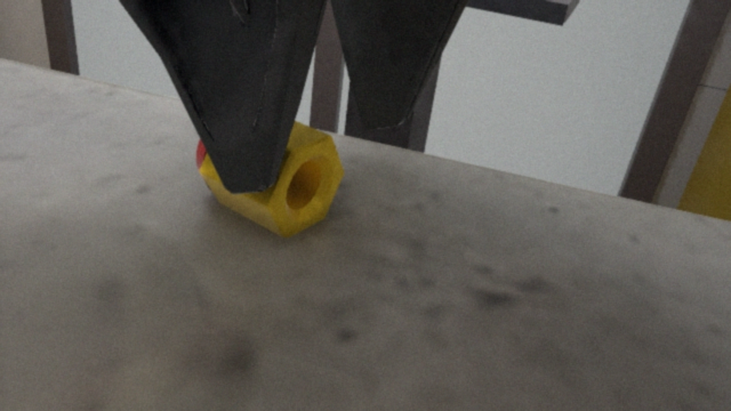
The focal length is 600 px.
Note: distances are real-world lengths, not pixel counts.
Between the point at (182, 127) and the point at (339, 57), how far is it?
120 centimetres
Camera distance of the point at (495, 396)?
10 centimetres
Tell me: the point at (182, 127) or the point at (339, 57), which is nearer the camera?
the point at (182, 127)
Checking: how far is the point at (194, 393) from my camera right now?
9 centimetres
